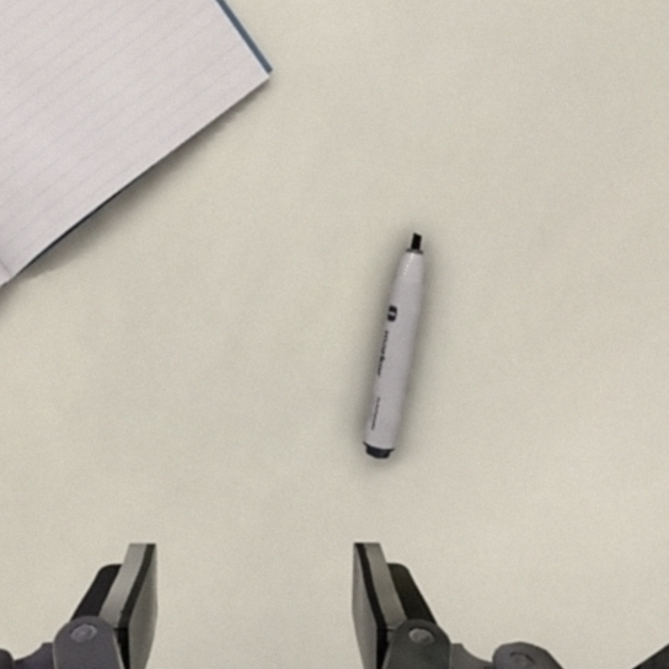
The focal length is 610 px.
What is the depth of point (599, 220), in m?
0.324
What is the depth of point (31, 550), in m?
0.364
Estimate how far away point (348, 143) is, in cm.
32.2
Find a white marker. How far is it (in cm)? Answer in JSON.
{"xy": [387, 418], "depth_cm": 32.6}
